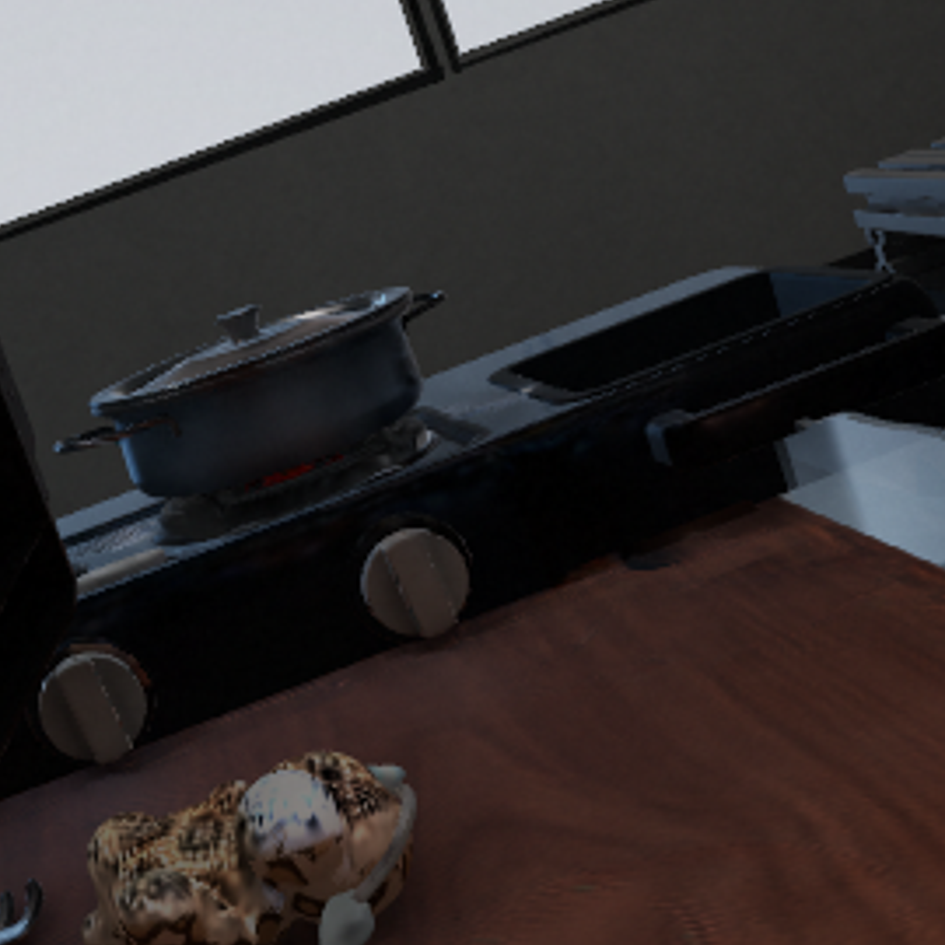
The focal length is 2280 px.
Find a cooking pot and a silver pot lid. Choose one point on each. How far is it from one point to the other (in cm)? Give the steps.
Cooking pot: pixel (313, 379), depth ≈ 62.9 cm
Silver pot lid: pixel (260, 348), depth ≈ 64.5 cm
Difference in the image plane ≈ 1.8 cm
Depth difference = 64.5 - 62.9 = 1.6 cm
Distance = √(difference in the image plane² + depth difference²) = √(1.8² + 1.6²) = 2.4 cm
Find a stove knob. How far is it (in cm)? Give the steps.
Location: (110, 722)
Edge pixels: (38, 708), (147, 708)
Size in the image = 147 - 38 = 109 px
True size ≈ 2.9 cm
Distance = focal length × true size / size in the image = 2280 × 2.9 / 109 = 60.7 cm
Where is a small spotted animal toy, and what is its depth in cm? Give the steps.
Location: (176, 904)
Edge pixels: (94, 892), (412, 843)
Size in the image = √((412 - 94)² + (892 - 843)²) = 322 px
True size ≈ 6.1 cm
Distance = focal length × true size / size in the image = 2280 × 6.1 / 322 = 43.2 cm
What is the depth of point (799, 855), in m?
0.391
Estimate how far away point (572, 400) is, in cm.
63.8
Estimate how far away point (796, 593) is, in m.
0.540
